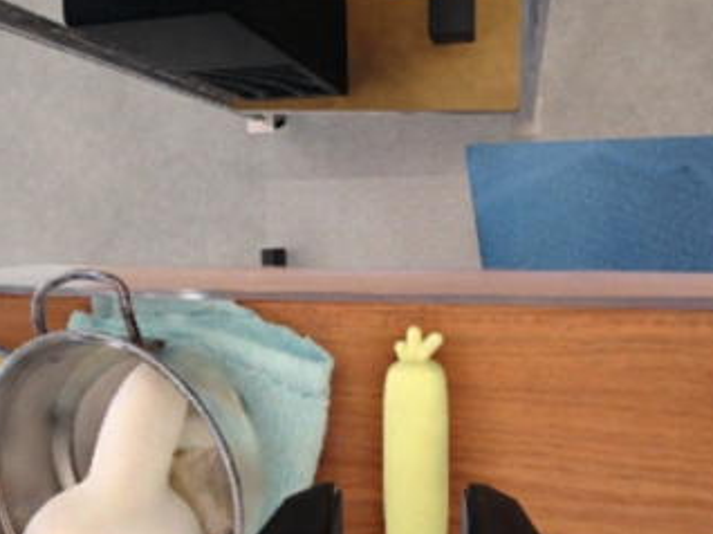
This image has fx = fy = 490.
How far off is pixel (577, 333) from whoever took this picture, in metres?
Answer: Roughly 0.148 m from the viewpoint.
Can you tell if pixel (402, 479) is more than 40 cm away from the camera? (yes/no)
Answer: no
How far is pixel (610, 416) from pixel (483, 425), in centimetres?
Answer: roughly 4.1 cm
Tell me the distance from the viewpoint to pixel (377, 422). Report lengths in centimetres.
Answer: 17.3 cm from the camera.
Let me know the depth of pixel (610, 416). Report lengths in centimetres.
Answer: 14.7 cm.
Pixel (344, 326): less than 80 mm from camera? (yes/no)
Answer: no
